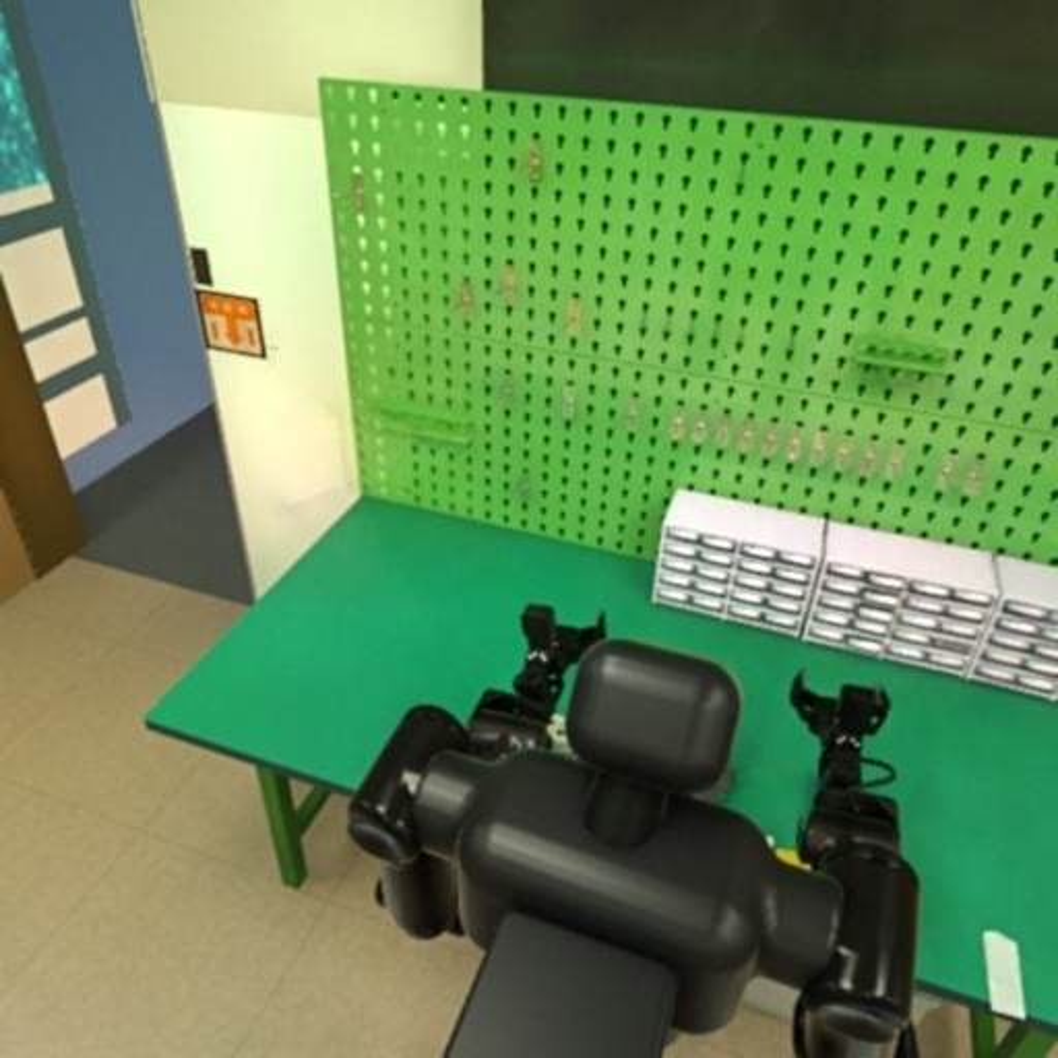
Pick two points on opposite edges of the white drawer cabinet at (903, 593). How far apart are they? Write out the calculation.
True span: about 26.0 cm
Opposite edges: (888, 658), (916, 539)
Apparent span = sqrt((916 - 888)^2 + (658 - 539)^2) = 122 px
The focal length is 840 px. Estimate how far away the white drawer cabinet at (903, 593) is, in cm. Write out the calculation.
Distance from the camera = focal length * true span / apparent span = 840 * 26.0 / 122 = 179.0 cm
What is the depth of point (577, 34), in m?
1.569
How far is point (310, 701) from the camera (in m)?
1.660
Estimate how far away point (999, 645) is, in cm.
170.3
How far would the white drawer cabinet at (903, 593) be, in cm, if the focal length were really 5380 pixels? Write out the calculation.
Distance from the camera = focal length * true span / apparent span = 5380 * 26.0 / 122 = 1146.6 cm
